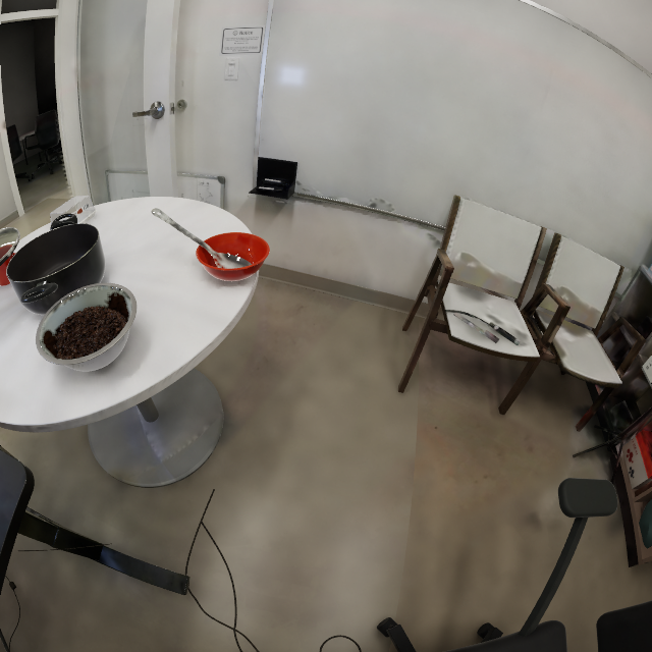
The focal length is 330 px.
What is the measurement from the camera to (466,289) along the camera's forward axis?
1446mm

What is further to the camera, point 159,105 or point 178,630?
point 159,105

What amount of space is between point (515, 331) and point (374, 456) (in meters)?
0.787

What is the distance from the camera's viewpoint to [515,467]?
119.7 centimetres

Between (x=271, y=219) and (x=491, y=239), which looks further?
(x=271, y=219)

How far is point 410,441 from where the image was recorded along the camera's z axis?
1263 mm

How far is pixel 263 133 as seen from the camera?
135.5 centimetres

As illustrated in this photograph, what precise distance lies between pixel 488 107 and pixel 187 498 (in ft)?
6.377

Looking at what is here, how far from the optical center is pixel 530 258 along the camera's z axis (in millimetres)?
1342

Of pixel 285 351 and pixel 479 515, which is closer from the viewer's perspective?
pixel 479 515

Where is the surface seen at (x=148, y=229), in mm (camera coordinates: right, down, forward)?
(-514, -279, 819)

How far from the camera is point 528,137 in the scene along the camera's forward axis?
108.3 centimetres

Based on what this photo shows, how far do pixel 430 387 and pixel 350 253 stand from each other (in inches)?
31.82

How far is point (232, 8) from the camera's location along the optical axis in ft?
3.080

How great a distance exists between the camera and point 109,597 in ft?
2.048

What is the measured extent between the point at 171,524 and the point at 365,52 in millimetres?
1952

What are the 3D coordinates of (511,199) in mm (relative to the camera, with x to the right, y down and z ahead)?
(884, -603, 1296)
